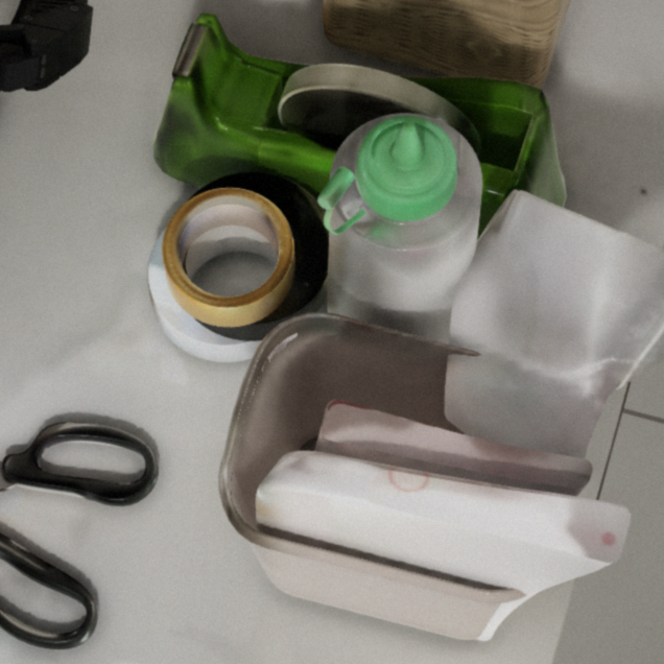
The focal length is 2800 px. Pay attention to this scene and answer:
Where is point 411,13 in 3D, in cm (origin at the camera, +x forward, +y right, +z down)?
(143.3, 4.1, -16.3)

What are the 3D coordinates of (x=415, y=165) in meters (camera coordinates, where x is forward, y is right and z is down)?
(1.245, 0.037, -0.074)

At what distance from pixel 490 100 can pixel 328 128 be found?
83mm

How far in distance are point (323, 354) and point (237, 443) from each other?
0.073 m

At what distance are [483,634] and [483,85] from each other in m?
0.270

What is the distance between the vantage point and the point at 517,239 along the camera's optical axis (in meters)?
1.318

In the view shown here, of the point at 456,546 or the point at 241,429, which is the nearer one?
the point at 456,546

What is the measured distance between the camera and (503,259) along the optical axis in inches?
51.76

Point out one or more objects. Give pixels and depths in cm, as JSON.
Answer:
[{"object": "gold roll", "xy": [245, 210], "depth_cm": 138.9}]

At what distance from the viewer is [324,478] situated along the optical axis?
3.911 feet

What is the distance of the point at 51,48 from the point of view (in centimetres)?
133.9

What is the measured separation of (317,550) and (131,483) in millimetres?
168

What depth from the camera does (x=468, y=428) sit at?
128.7cm

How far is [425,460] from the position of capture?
47.57 inches

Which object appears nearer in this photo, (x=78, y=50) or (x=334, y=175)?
(x=334, y=175)

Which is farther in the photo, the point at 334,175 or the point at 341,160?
the point at 341,160

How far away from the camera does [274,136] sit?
55.36 inches

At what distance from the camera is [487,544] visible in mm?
1199
